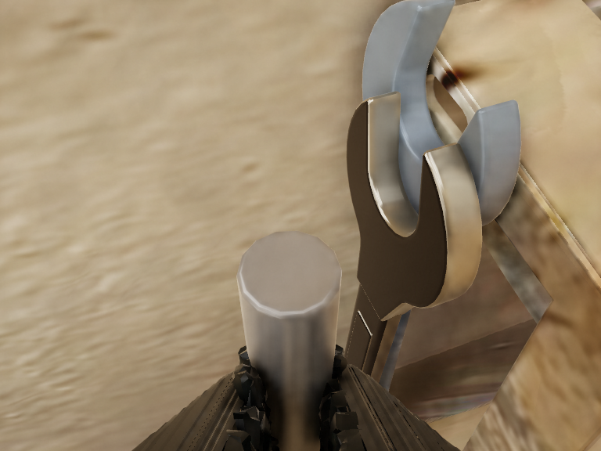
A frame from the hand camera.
In the actual world, the dark brown open-ended wrench at [443, 242] is how far from the spot at pixel [261, 397]? (in mm) Format: JSON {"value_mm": 36}
Distance, the spot at pixel [431, 139] to the spot at pixel [48, 111]? (in mm) Format: JSON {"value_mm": 58}
Do you think the spot at pixel [261, 397] or the dark brown open-ended wrench at [443, 242] is closer to the camera? Format: JSON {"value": "spot at pixel [261, 397]"}
